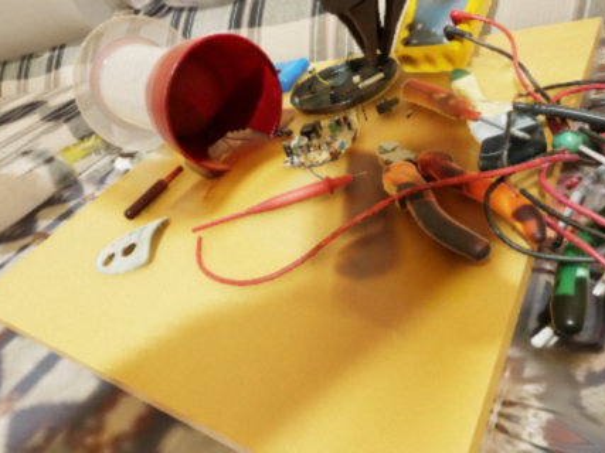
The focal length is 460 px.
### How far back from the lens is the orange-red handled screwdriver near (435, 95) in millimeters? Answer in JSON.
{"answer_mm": 382}

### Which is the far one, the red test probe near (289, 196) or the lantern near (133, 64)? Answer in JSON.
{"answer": "lantern"}

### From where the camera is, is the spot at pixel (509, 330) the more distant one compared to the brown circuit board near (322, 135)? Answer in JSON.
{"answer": false}

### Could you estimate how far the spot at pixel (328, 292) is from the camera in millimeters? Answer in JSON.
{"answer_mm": 274}

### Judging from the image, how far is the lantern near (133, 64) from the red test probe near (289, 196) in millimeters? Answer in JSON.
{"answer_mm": 262}

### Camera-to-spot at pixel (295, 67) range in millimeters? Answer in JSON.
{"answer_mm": 575}

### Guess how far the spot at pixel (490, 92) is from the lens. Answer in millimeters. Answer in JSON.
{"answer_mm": 393}

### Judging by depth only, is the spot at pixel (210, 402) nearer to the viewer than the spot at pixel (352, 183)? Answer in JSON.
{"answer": true}

